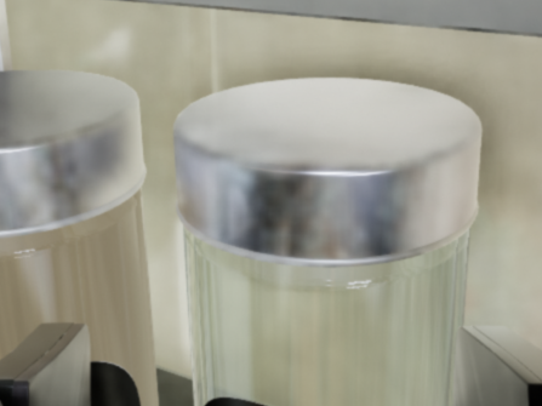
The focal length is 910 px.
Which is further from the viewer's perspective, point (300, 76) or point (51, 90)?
point (300, 76)

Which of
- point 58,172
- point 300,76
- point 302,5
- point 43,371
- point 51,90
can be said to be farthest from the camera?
point 300,76

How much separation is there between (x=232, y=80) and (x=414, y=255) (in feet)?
0.23

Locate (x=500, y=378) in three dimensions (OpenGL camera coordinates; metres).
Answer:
(0.028, -0.021, -0.111)

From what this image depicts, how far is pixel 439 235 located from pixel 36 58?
0.12 metres

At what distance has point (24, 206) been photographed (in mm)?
125

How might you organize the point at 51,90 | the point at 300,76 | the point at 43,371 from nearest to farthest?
1. the point at 43,371
2. the point at 51,90
3. the point at 300,76

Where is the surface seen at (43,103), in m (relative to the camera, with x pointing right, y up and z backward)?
(-0.035, 0.015, -0.139)

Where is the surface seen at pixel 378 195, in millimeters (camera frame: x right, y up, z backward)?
(13, 1, -113)

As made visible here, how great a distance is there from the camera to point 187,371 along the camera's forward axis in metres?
0.21

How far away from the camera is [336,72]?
16.5 cm

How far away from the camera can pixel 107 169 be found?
13.2 centimetres

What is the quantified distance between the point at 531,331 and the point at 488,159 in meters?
0.03

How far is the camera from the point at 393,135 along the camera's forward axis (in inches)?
4.81

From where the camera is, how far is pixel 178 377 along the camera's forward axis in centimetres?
20.7

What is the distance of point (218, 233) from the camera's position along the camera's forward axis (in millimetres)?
121

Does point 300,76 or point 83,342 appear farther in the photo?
point 300,76

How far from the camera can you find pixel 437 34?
15.2cm

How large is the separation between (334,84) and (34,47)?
0.281 ft

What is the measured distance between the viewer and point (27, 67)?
20.5cm

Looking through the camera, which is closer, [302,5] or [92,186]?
[302,5]

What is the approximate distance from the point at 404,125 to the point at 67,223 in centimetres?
5.0
